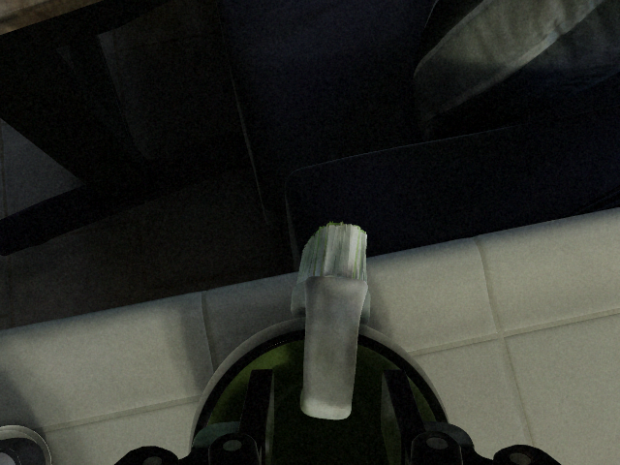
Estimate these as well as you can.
Prompt: The spot at column 187, row 255 — depth? (in mm)
Response: 1261 millimetres

Prompt: what is the distance from camera to the spot at column 203, row 73 minus the distance to the spot at column 526, row 290
(in mm)
Response: 1067 millimetres

Prompt: Measure the spot at column 205, row 152 to the spot at column 216, row 117, straight line. (in mm)
Response: 186 millimetres

Prompt: What's the depth to the spot at column 205, row 152? (in mm)
Response: 1188 millimetres

